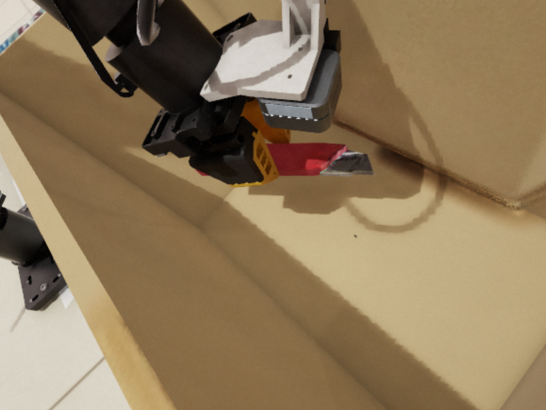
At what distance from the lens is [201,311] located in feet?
0.55

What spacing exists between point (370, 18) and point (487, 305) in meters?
0.22

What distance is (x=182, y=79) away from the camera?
0.657ft

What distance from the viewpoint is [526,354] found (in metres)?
0.21

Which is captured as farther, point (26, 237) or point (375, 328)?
point (26, 237)

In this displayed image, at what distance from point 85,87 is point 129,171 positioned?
0.281ft

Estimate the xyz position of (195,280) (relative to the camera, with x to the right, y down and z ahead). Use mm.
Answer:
(-48, 47, 206)

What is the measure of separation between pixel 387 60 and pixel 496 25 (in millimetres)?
82

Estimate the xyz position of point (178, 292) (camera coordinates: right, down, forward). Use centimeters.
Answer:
(-4.8, 4.5, 16.9)

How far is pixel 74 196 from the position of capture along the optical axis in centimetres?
19.5

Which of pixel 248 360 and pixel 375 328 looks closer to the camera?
pixel 248 360

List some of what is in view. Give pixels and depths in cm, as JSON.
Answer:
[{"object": "red utility knife", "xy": [308, 154], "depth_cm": 27.6}]

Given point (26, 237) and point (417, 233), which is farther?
point (26, 237)

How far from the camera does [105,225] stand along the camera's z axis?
18.5cm

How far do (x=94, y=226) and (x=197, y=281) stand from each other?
0.07 m

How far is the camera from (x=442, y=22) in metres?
0.17

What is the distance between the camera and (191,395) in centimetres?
10.0

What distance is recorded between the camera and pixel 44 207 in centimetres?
16.6
